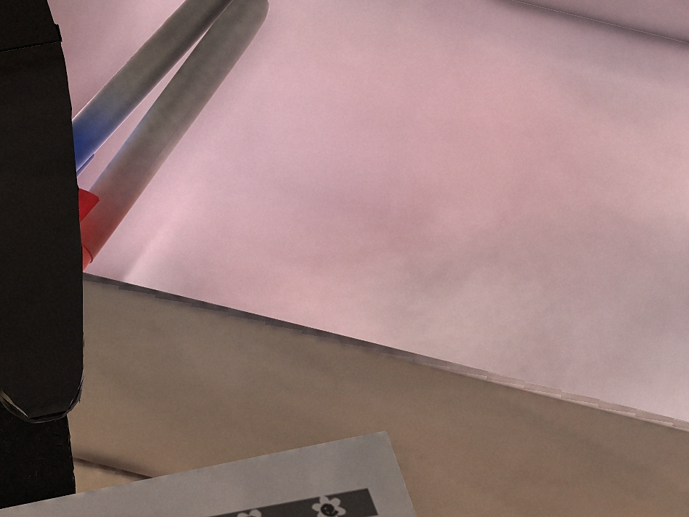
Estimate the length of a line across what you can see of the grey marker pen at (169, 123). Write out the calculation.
Actual size ~ 1.2 cm
Opposite edges: (149, 109), (184, 134)
Apparent size = sqrt((184 - 149)**2 + (134 - 109)**2) = 43 px
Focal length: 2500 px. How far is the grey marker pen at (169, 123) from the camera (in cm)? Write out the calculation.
Distance = focal length * actual size / apparent size = 2500 * 1.2 / 43 = 69.8 cm
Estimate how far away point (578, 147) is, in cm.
68.3
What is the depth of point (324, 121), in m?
0.683
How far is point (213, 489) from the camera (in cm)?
39.3
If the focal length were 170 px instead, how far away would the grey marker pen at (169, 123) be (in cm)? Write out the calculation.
Distance = focal length * actual size / apparent size = 170 * 1.2 / 43 = 4.7 cm
